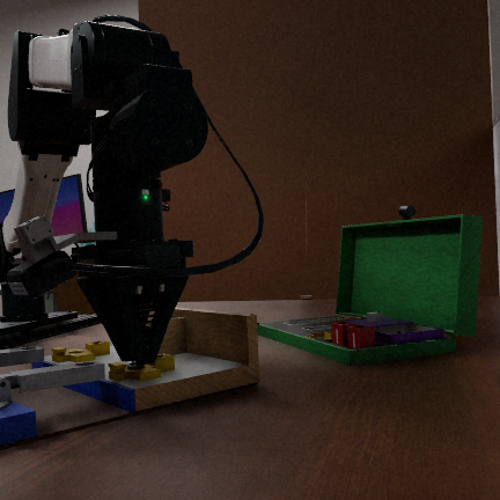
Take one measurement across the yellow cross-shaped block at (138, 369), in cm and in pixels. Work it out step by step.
Actual size: about 5.9 cm
Edge pixels: (108, 375), (174, 363)
Size in pixels = sqrt((174 - 108)^2 + (375 - 363)^2) = 67 px
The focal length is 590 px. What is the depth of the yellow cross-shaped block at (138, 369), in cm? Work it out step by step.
Depth = focal length * actual size / size in pixels = 590 * 5.9 / 67 = 52.0 cm
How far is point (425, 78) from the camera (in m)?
1.297
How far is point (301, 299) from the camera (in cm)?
136.2
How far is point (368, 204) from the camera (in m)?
1.324
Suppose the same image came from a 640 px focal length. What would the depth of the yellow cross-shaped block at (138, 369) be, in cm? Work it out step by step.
Depth = focal length * actual size / size in pixels = 640 * 5.9 / 67 = 56.4 cm
